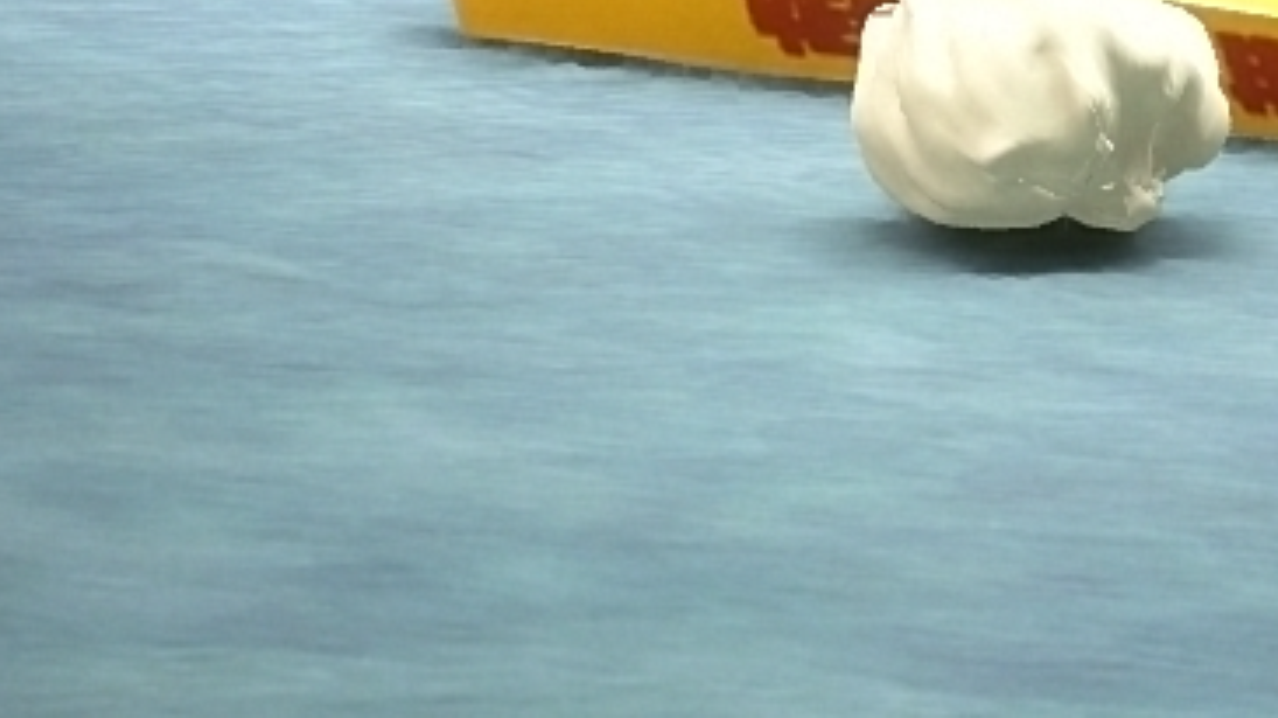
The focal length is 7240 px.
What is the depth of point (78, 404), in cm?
50.0
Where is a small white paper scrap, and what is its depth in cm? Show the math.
Pixel: (1024, 82)
Edge pixels: (861, 37), (1204, 167)
Span in the image = sqrt((1204 - 861)^2 + (167 - 37)^2) = 367 px
Actual span ≈ 3.1 cm
Distance = focal length * actual span / span in the image = 7240 * 3.1 / 367 = 61.2 cm
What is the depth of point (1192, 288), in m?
0.56
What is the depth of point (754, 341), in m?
0.53
